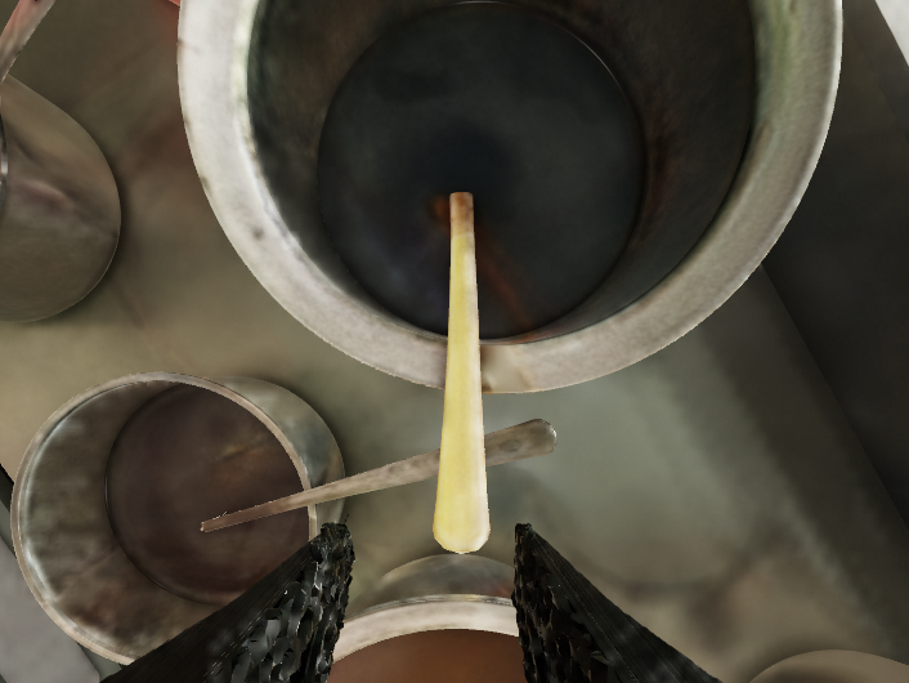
How far away from the fingertips is the yellow-handled utensil? [meters] Just the number.

0.035

How far away from the fingertips is the ladle at column 417, row 468? [meters] Just the number.

0.102

How far away from the fingertips is the spot at pixel column 350, row 38? [meters] Just the number.

0.286

How far away from the fingertips is the spot at pixel column 166, row 522? [meters] Just the number.

0.283

